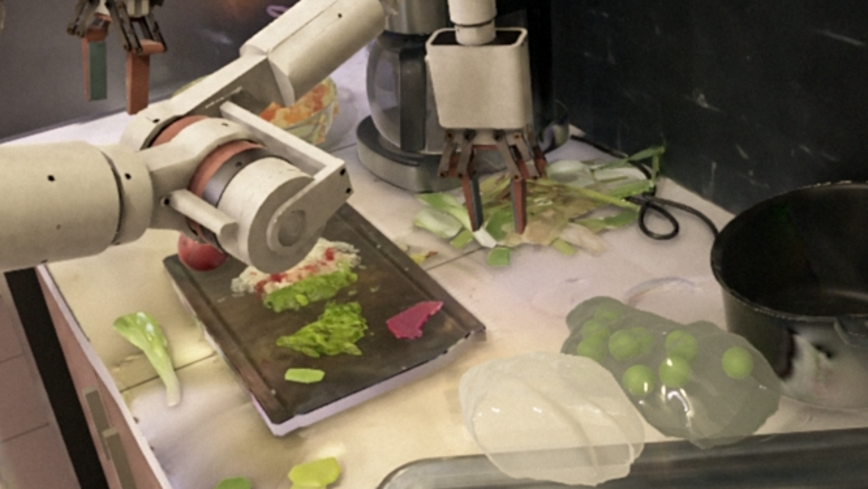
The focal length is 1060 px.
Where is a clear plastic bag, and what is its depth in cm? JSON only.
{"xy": [484, 389], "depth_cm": 80.6}
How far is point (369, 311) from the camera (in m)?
0.987
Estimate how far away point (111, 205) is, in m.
0.577
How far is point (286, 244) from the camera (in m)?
0.646
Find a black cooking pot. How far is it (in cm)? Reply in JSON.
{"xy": [796, 269], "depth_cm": 96.7}
